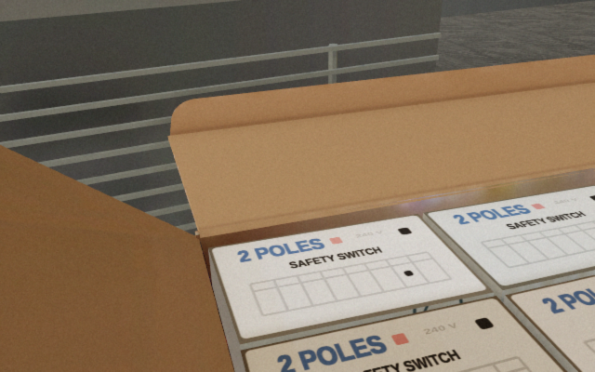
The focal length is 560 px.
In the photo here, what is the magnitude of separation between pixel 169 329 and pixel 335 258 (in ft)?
0.17

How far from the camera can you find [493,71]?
343 mm

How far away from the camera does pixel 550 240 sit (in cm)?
15.2

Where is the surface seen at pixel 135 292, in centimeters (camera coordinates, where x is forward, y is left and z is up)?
(10.8, 3.1, -2.1)

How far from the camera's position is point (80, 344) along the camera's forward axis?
0.09 meters

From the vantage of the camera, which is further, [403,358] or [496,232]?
[496,232]

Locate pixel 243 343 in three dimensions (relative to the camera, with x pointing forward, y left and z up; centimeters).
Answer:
(11.9, 1.2, -3.3)

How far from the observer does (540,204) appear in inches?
6.63

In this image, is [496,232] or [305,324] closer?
[305,324]

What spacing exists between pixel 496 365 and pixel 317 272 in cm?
4.7

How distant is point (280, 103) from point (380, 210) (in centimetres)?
16.0

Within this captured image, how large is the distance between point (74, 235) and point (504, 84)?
0.30 metres

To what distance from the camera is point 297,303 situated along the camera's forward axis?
130mm

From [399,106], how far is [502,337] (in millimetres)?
226

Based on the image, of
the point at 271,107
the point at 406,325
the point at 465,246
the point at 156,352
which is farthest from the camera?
the point at 271,107

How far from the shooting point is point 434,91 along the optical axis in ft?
1.10

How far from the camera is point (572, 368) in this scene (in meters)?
0.11

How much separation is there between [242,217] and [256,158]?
74 mm

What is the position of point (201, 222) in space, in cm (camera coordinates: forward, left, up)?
(15.7, 2.7, -1.0)

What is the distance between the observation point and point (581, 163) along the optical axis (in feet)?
0.60

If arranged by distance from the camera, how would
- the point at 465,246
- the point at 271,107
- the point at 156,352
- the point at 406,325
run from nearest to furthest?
the point at 156,352 → the point at 406,325 → the point at 465,246 → the point at 271,107

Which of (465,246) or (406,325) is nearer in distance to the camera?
(406,325)

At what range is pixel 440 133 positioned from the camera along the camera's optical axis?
248 millimetres
